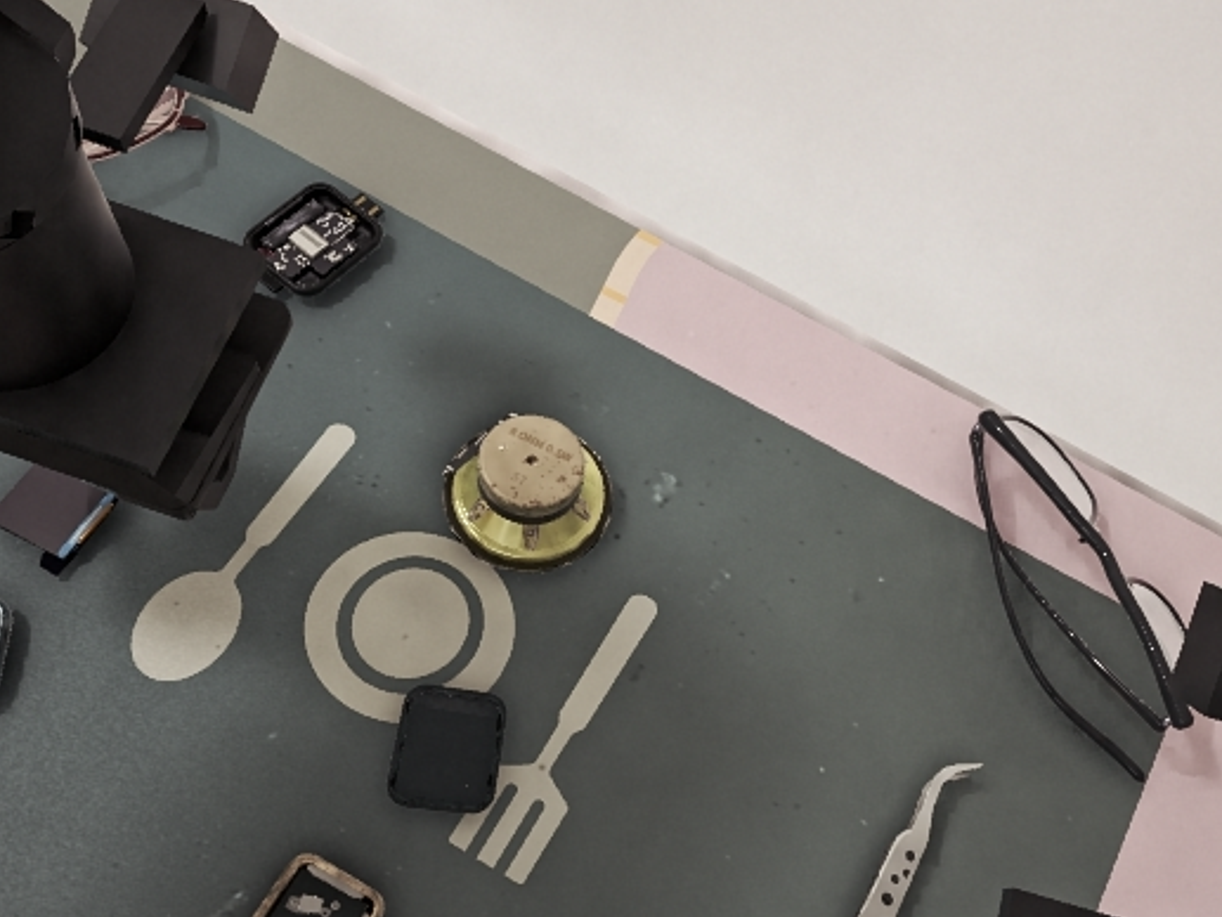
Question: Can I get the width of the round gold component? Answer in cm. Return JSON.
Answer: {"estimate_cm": 5.7}

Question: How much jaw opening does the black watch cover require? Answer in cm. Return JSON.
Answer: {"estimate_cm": 3.4}

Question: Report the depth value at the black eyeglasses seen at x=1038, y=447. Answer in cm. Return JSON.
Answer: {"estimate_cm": 51.9}

